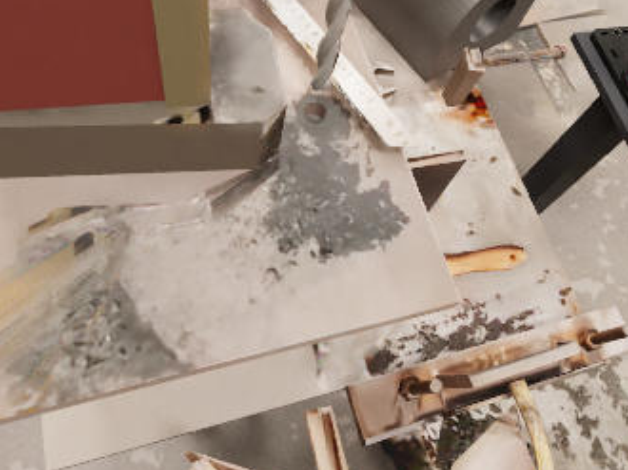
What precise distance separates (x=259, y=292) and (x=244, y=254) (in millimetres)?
31

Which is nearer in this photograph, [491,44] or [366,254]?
[366,254]

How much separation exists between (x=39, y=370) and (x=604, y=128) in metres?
0.756

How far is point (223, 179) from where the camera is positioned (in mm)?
442

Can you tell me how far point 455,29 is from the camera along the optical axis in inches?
25.49

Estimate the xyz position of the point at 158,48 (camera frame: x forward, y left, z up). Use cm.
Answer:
(33.3, 9.0, 10.9)

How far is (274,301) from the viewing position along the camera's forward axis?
0.410 metres

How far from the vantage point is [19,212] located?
41.0 cm

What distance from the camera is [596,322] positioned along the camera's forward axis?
61.3 cm

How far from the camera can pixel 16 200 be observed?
41.3cm

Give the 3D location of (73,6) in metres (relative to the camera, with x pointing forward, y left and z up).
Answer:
(0.298, 0.125, 0.119)

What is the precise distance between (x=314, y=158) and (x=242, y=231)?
86 mm

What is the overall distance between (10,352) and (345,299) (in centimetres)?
22.0

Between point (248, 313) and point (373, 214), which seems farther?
point (373, 214)

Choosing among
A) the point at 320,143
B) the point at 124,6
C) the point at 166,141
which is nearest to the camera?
the point at 124,6

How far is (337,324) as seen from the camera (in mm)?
409

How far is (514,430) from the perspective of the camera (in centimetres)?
52.7
